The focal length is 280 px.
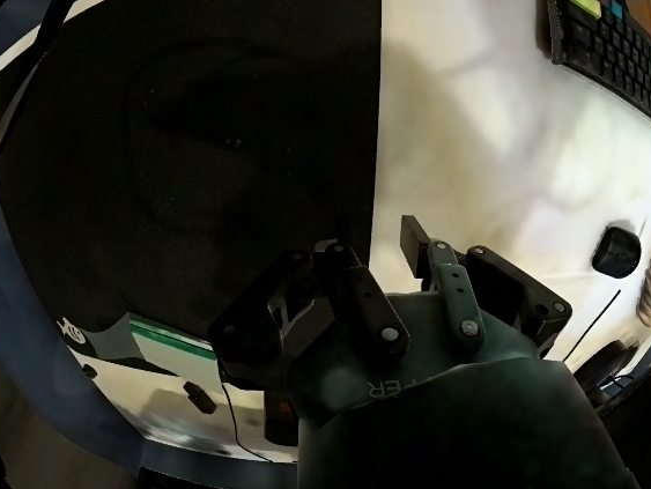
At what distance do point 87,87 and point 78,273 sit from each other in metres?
0.20

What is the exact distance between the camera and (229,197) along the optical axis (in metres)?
0.19

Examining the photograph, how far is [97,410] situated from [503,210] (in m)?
0.71

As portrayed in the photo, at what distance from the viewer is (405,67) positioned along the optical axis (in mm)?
153

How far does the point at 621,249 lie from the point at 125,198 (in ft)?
1.68

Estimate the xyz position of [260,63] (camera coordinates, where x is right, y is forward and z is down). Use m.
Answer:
(-0.042, 0.149, -0.114)

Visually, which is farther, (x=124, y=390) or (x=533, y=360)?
(x=124, y=390)

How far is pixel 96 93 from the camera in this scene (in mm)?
145

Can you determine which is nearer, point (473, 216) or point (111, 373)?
point (473, 216)

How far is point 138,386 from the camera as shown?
327 mm

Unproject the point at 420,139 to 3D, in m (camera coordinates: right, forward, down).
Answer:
(0.065, 0.177, -0.073)

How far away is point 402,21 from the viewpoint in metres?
0.14

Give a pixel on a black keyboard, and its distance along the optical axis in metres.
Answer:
(586, 57), 0.104 metres

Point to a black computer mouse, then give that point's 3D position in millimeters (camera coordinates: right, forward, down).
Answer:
[614, 254], at (335, 201, 14)

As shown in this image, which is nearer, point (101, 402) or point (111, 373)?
point (111, 373)

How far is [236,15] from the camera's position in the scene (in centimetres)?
13.1

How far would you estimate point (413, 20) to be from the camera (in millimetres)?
136

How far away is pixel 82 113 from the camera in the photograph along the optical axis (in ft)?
0.49
